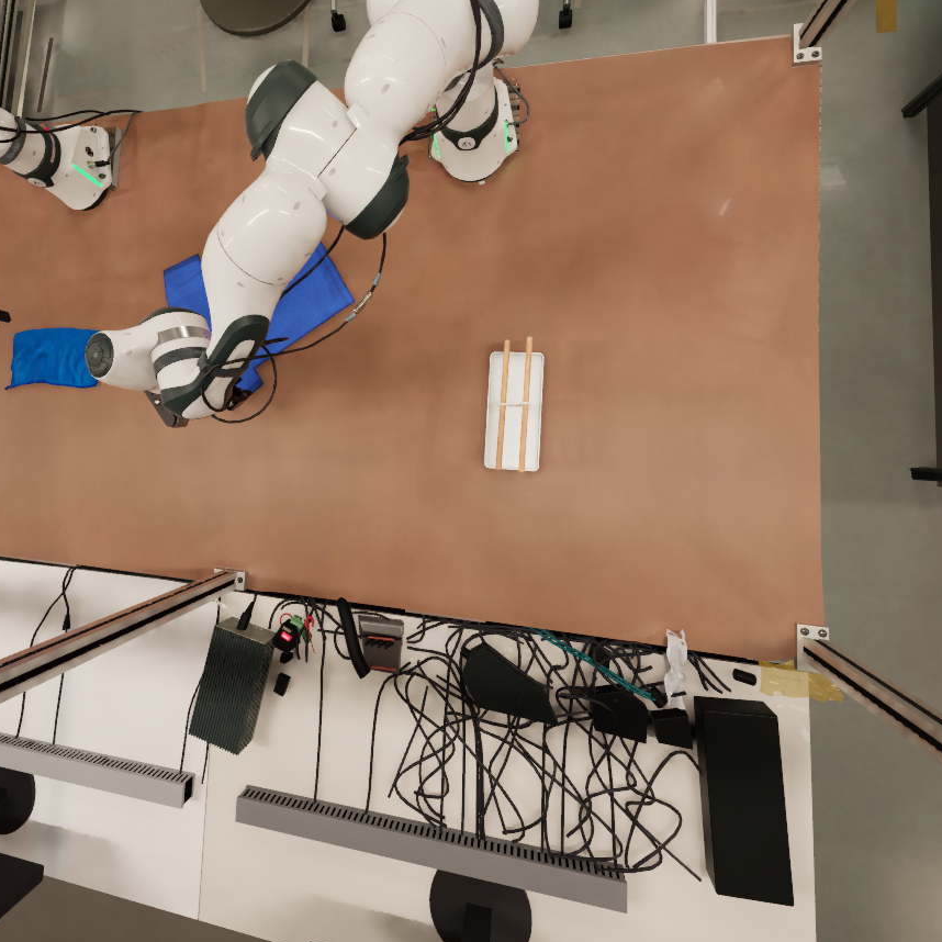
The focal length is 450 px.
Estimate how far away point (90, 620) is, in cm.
113.6
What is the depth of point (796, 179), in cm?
87.1
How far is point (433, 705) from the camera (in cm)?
94.5
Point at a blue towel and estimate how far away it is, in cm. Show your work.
Location: (44, 356)
Edge pixels: (51, 328), (52, 385)
Apparent size = √((52 - 51)² + (385 - 328)²) = 57 px
True size ≈ 15.4 cm
Distance from the camera = focal length · true size / apparent size = 450 · 15.4 / 57 = 121.6 cm
